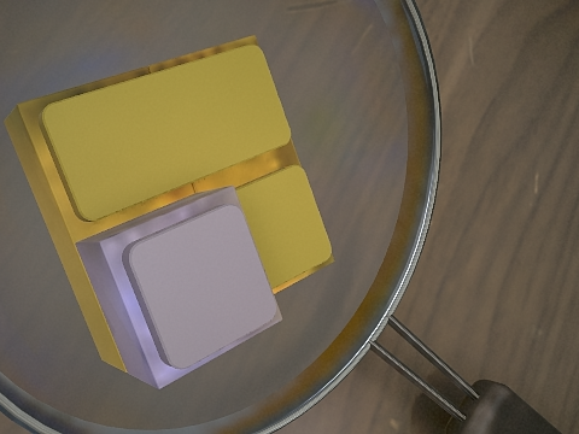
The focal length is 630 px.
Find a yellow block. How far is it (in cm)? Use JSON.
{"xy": [168, 132], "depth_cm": 14.4}
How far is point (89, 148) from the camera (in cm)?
13.5
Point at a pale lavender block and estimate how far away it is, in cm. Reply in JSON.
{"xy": [165, 327], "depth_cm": 12.0}
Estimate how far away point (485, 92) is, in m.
0.246
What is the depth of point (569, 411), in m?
0.203
